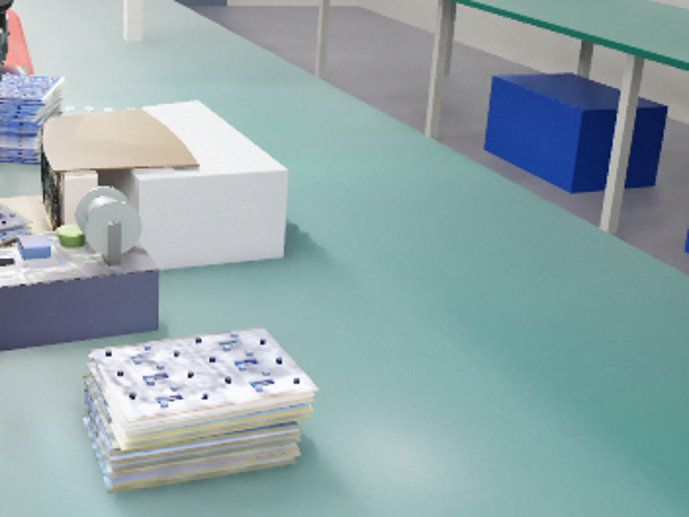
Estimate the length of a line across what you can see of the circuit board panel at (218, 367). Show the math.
Real size ≈ 16.6 cm
Opposite edges: (107, 386), (289, 356)
Size in pixels = √((289 − 107)² + (386 − 356)²) = 184 px
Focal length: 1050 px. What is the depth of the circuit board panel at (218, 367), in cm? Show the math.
Distance = focal length × real size ÷ size in pixels = 1050 × 16.6 ÷ 184 = 94.7 cm
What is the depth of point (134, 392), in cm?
85.8
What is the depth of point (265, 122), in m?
2.061
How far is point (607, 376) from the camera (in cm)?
112.1
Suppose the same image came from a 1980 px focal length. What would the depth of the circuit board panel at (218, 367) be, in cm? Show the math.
Distance = focal length × real size ÷ size in pixels = 1980 × 16.6 ÷ 184 = 178.6 cm
